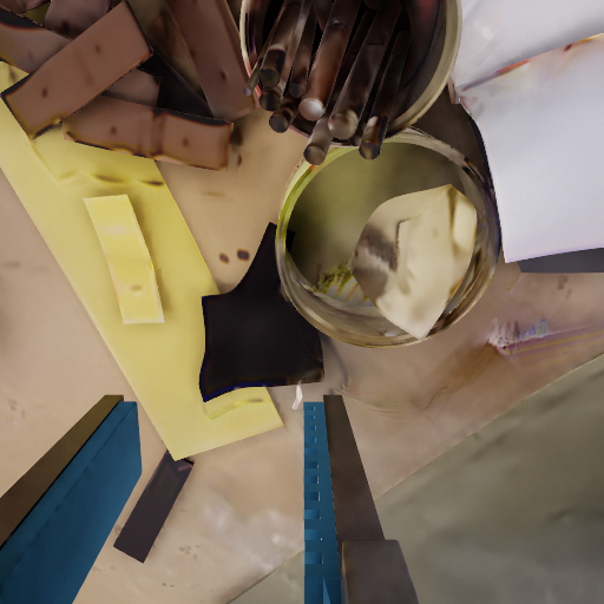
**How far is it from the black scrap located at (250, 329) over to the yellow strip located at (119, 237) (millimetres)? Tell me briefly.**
Straight line: 76 millimeters.

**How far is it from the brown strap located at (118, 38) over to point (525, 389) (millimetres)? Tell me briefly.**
Straight line: 255 millimeters.

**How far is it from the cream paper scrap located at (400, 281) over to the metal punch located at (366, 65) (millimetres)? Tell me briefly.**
Straight line: 83 millimeters.

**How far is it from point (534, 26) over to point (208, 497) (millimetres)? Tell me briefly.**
Straight line: 289 millimeters.

